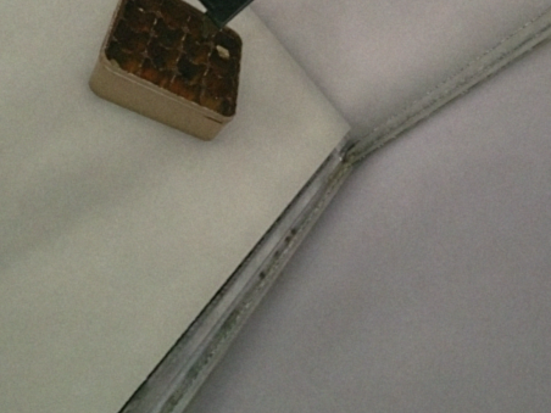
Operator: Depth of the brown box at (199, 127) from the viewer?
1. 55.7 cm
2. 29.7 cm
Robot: 1
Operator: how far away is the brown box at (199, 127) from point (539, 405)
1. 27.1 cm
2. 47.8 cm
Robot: 2
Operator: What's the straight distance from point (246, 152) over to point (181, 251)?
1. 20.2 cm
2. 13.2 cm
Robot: 1
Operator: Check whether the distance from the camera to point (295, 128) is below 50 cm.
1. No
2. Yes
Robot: 1
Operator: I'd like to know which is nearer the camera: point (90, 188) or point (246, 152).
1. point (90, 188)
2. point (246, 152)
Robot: 1
